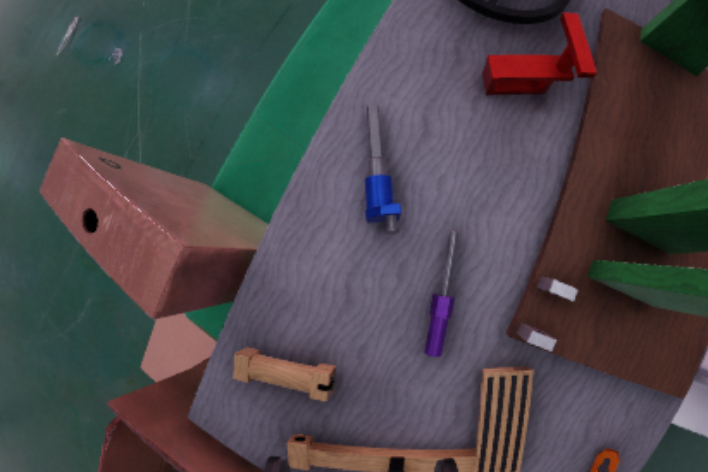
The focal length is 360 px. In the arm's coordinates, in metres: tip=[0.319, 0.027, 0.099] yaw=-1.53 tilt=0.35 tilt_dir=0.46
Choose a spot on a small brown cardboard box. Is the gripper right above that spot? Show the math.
Small brown cardboard box: pixel (200, 250)
Spot straight below the gripper: (396, 352)
Offset right in the image ≈ -0.115 m
Offset up in the image ≈ 0.068 m
Image right, in the arm's axes = (cos(yaw), sin(yaw)) = (cos(-1.53), sin(-1.53)) = (0.041, -0.999)
Image up, in the arm's axes = (-sin(yaw), cos(yaw)) = (0.999, 0.041)
Move = offset right × image right + offset up × image up = -0.115 × (0.041, -0.999) + 0.068 × (0.999, 0.041) = (0.063, 0.118) m
Goal = tip + move = (0.319, 0.027) + (0.063, 0.118) = (0.382, 0.145) m
Length of the move = √(0.063² + 0.118²) = 0.134 m
Lined up (within 0.02 m)? 0.134 ≥ 0.02, so no
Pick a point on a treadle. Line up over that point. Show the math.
Treadle: pixel (496, 445)
Spot straight below the gripper: (396, 352)
Offset right in the image ≈ 0.071 m
Offset up in the image ≈ -0.065 m
Image right, in the arm's axes = (cos(yaw), sin(yaw)) = (cos(-1.53), sin(-1.53)) = (0.041, -0.999)
Image up, in the arm's axes = (-sin(yaw), cos(yaw)) = (0.999, 0.041)
Move = offset right × image right + offset up × image up = 0.071 × (0.041, -0.999) + (-0.065) × (0.999, 0.041) = (-0.062, -0.074) m
Goal = tip + move = (0.319, 0.027) + (-0.062, -0.074) = (0.257, -0.047) m
Length of the move = √((-0.062)² + (-0.074)²) = 0.097 m
Lined up to begin with (within 0.02 m)? 0.097 ≥ 0.02, so no
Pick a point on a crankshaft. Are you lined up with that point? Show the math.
Crankshaft: pixel (378, 190)
Spot straight below the gripper: (396, 352)
Offset right in the image ≈ -0.011 m
Offset up in the image ≈ 0.108 m
Image right, in the arm's axes = (cos(yaw), sin(yaw)) = (cos(-1.53), sin(-1.53)) = (0.041, -0.999)
Image up, in the arm's axes = (-sin(yaw), cos(yaw)) = (0.999, 0.041)
Move = offset right × image right + offset up × image up = -0.011 × (0.041, -0.999) + 0.108 × (0.999, 0.041) = (0.107, 0.015) m
Goal = tip + move = (0.319, 0.027) + (0.107, 0.015) = (0.426, 0.042) m
Length of the move = √(0.107² + 0.015²) = 0.108 m
Lined up (within 0.02 m)? 0.108 ≥ 0.02, so no
